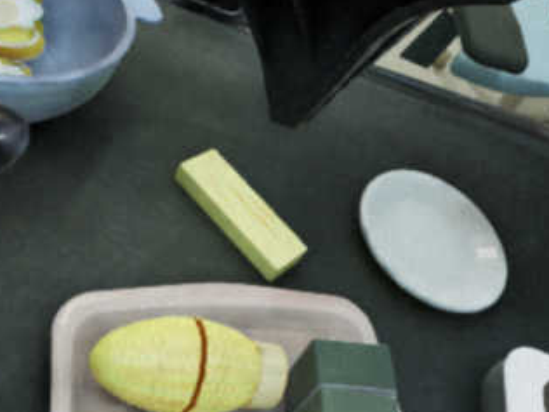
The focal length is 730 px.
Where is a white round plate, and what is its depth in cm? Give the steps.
Position in the image: (424, 221)
Edges: (372, 180), (494, 302)
Span in pixels = √((494 − 372)² + (302 − 180)²) = 173 px
True span ≈ 9.8 cm
Depth = focal length × true span ÷ span in pixels = 730 × 9.8 ÷ 173 = 41.4 cm
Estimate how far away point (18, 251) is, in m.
0.316
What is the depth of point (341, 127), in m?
0.481
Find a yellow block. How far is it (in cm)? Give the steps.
Position in the image: (273, 235)
Edges: (191, 158), (290, 267)
Span in pixels = √((290 − 191)² + (267 − 158)²) = 147 px
True span ≈ 7.7 cm
Depth = focal length × true span ÷ span in pixels = 730 × 7.7 ÷ 147 = 38.2 cm
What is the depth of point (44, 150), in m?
0.359
